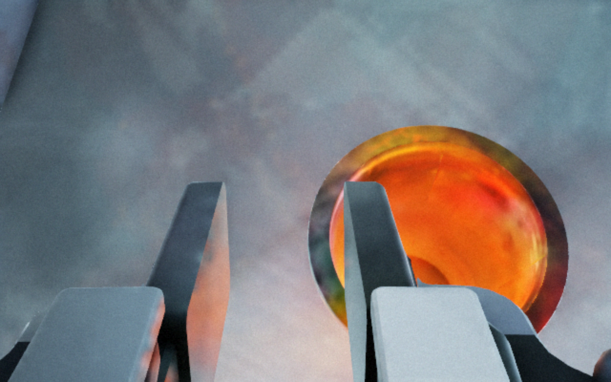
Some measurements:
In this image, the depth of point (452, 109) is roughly 0.207 m.
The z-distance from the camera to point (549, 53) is 0.215 m.
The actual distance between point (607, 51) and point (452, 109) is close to 0.059 m.
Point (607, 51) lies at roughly 0.215 m from the camera.
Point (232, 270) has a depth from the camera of 0.185 m.
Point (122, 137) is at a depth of 0.204 m.
